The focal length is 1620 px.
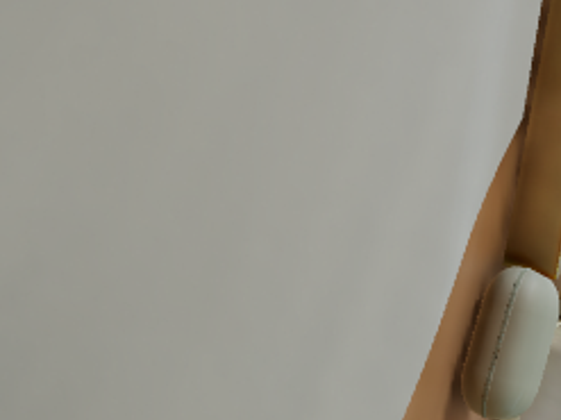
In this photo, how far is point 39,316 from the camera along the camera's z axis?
114 mm

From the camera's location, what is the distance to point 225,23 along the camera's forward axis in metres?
0.144

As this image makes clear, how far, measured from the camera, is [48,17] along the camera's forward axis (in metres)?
0.103

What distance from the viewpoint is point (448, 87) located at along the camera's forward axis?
29.2 centimetres

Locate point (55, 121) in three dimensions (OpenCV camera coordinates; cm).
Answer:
(-1.5, -0.6, 10.9)

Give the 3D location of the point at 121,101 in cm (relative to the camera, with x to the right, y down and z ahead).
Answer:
(-1.2, -0.8, 12.1)

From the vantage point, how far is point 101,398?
0.434 feet

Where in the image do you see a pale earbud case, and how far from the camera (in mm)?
(498,366), 533 mm

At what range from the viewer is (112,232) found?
12.6 centimetres

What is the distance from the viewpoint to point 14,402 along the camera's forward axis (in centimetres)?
11.3

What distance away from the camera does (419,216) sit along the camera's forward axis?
29.0 centimetres
